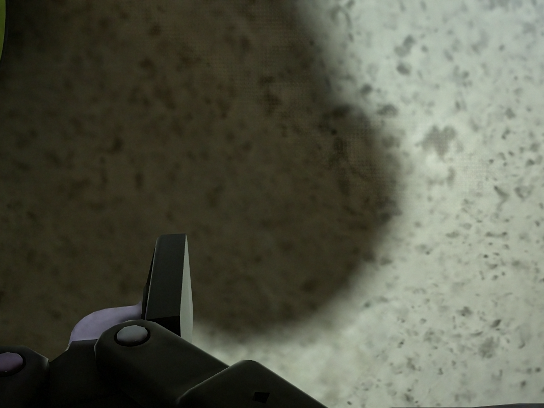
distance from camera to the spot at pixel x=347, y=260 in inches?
13.3 inches

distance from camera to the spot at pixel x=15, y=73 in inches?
12.8 inches

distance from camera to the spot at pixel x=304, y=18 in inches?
12.0 inches

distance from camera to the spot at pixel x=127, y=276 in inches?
13.9 inches

